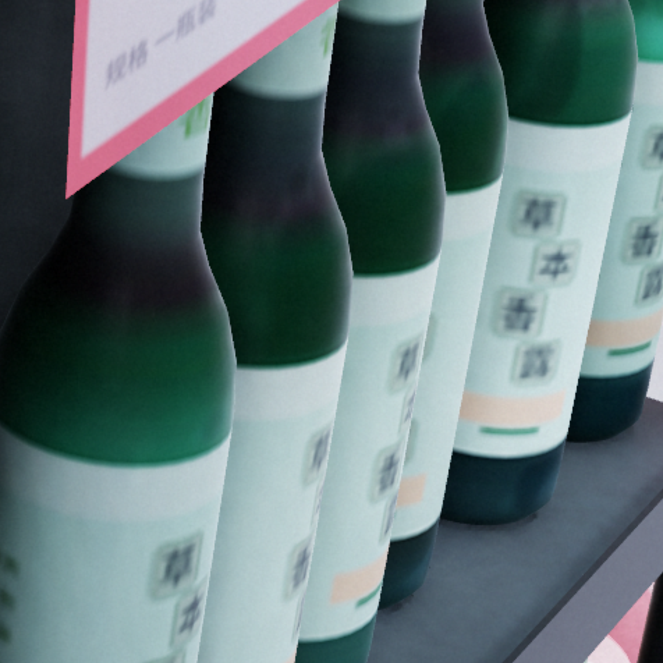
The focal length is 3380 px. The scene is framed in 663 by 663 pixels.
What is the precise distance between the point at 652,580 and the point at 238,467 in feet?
0.795

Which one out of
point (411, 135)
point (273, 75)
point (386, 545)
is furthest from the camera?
point (386, 545)

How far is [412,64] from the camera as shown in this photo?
734mm

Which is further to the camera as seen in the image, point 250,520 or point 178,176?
point 250,520

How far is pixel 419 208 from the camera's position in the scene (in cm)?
73.9

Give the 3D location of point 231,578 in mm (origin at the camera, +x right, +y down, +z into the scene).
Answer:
(-21, 52, 710)

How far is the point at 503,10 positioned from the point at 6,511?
238 mm

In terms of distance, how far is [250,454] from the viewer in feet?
2.287

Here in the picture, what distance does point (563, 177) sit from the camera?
843 millimetres

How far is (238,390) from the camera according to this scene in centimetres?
69.0

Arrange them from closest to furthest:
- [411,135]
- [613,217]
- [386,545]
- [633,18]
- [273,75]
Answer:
[273,75] < [411,135] < [386,545] < [633,18] < [613,217]

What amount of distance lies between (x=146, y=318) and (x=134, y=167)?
29mm

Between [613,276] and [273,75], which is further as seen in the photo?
[613,276]

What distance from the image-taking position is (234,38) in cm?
50.7

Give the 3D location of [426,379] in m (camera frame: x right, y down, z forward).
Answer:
(0.023, 0.012, 0.809)

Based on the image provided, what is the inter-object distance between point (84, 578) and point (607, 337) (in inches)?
11.87

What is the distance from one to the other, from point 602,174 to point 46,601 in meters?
0.248

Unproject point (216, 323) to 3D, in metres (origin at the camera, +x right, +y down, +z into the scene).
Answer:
(-0.022, -0.001, 0.647)

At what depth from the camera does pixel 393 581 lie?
833 millimetres

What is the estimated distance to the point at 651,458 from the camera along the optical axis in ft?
3.077

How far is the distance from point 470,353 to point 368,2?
13.1 cm

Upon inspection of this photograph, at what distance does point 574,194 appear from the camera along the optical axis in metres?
0.846

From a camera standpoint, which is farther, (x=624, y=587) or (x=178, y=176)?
(x=624, y=587)
